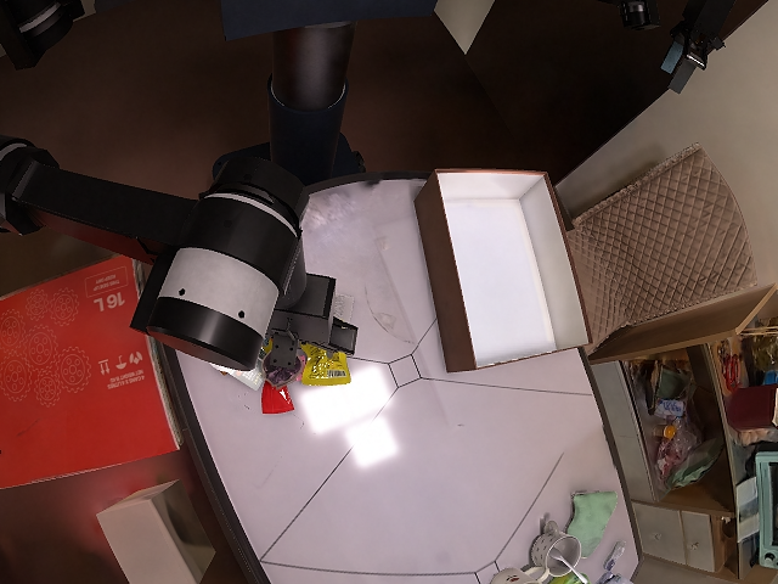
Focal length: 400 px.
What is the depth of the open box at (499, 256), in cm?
75.9
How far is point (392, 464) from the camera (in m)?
0.637
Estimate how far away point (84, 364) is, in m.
0.618
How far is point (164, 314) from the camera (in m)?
0.160
